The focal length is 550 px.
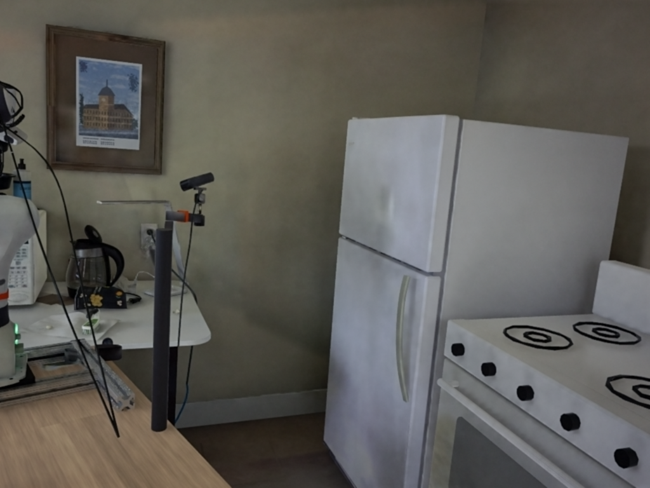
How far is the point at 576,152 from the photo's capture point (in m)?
1.832

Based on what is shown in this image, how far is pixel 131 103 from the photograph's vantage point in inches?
92.12

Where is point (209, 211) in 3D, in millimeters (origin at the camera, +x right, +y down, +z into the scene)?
(-539, -149, 2554)

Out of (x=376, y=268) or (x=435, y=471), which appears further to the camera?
(x=376, y=268)

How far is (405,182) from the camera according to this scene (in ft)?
5.991

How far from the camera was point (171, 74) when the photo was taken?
2382mm

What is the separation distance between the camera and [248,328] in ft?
8.975

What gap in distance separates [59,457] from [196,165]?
65.56 inches

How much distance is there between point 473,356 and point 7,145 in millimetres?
1643

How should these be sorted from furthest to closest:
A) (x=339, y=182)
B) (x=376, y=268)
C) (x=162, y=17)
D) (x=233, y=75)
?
(x=339, y=182)
(x=233, y=75)
(x=162, y=17)
(x=376, y=268)

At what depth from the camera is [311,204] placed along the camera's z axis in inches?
107.51

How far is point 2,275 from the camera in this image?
122.9 cm

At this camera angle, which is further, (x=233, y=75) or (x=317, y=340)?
(x=317, y=340)

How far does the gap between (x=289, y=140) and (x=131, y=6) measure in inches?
34.33

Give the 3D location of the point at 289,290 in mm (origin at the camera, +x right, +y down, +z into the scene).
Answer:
(-178, 236, 2777)

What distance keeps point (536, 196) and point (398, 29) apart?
1.330 m

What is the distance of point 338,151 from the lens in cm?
272.9

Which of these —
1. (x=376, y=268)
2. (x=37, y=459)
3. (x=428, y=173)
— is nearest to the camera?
(x=37, y=459)

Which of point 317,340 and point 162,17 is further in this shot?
point 317,340

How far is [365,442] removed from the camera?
2.104 metres

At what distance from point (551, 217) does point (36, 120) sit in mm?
2015

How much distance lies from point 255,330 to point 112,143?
43.46 inches

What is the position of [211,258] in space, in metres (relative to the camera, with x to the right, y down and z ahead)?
(-0.537, 0.071, 2.601)
